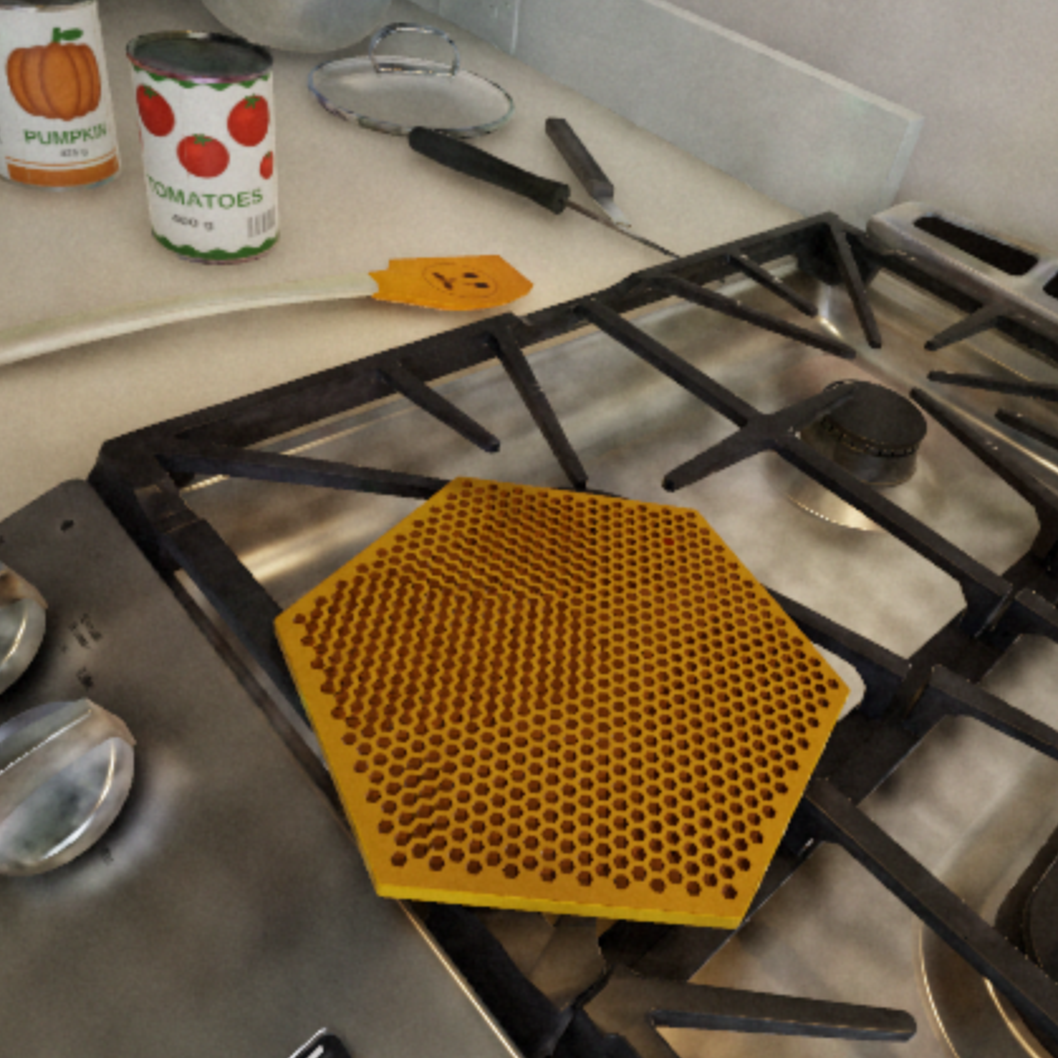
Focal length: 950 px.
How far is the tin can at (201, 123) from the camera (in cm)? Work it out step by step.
Actual size: about 13.4 cm
Edges: (198, 30), (208, 264)
Apparent size = sqrt((208 - 198)^2 + (264 - 30)^2) = 234 px
Depth = focal length * actual size / apparent size = 950 * 13.4 / 234 = 54.4 cm
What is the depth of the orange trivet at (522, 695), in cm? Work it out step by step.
Actual size: about 17.9 cm
Edges: (290, 673), (832, 726)
Apparent size = sqrt((832 - 290)^2 + (726 - 673)^2) = 545 px
Depth = focal length * actual size / apparent size = 950 * 17.9 / 545 = 31.2 cm
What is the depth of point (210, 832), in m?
0.284
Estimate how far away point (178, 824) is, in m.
0.286
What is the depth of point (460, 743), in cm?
28.9
